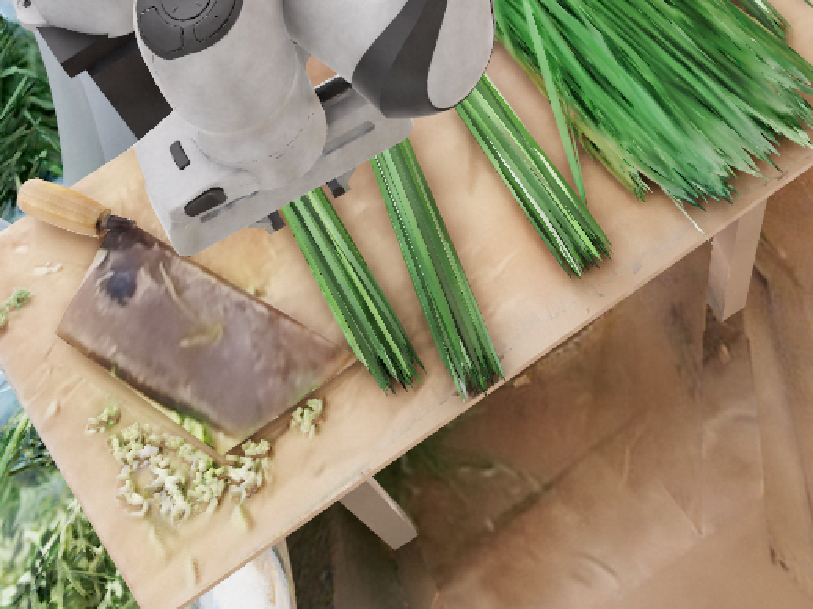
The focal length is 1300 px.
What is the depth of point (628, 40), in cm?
106.3
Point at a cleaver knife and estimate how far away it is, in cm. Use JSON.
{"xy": [237, 383], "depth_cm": 102.8}
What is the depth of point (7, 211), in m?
1.420
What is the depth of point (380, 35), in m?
0.769
